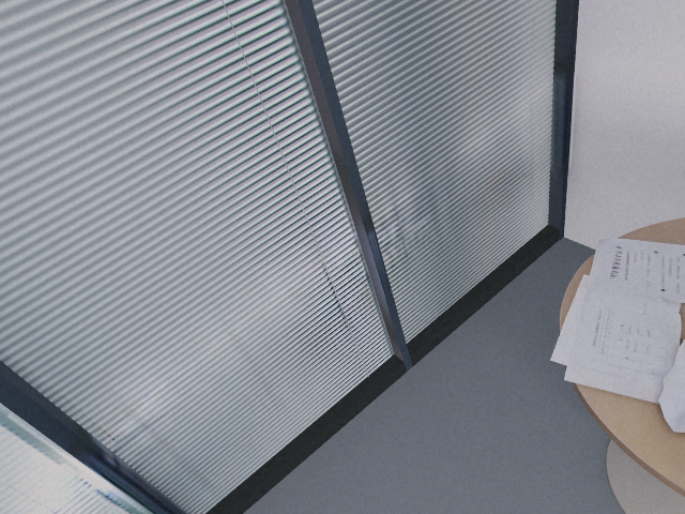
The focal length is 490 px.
deeper of the white printed instruction sheet at (x=621, y=260) and the spot at pixel (x=623, y=437) = white printed instruction sheet at (x=621, y=260)
camera depth of the spot at pixel (x=649, y=361) (cm) = 108
the spot at pixel (x=582, y=374) camera depth (cm) = 109
closer: the spot at pixel (x=642, y=405) or the spot at pixel (x=638, y=511) = spot at pixel (x=642, y=405)
the spot at pixel (x=585, y=390) distance to camera (cm) = 107
range to the spot at pixel (x=625, y=320) (cm) = 116
d(the white printed instruction sheet at (x=621, y=260), the spot at pixel (x=582, y=374)) (cm) = 38
